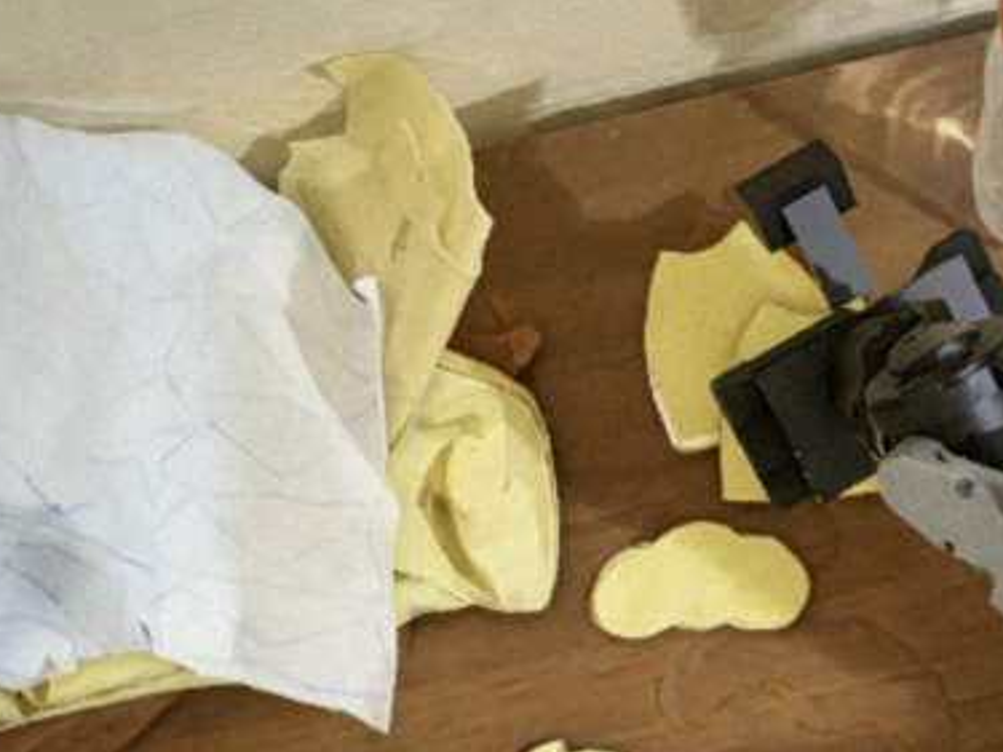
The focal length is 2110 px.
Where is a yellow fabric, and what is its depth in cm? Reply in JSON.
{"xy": [391, 161], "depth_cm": 98.4}
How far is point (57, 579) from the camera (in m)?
0.944
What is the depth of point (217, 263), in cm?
99.5
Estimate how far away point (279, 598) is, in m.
0.971
